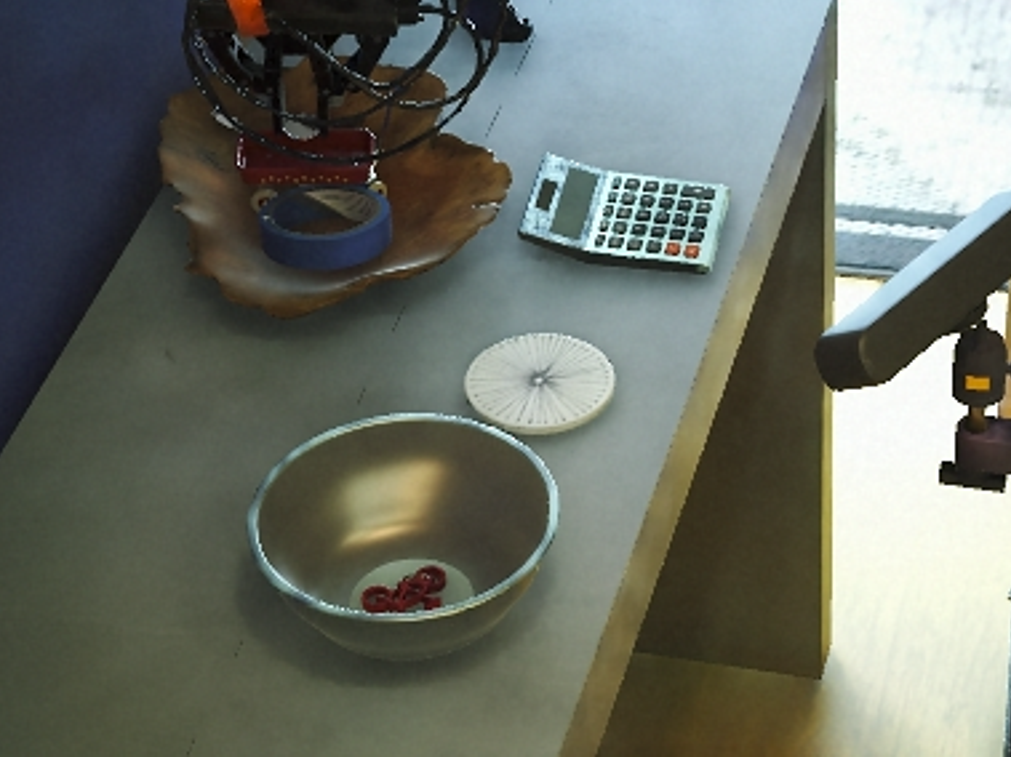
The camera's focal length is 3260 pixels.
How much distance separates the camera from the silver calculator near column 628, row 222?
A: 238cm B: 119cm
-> A
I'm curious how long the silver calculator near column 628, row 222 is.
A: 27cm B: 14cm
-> B
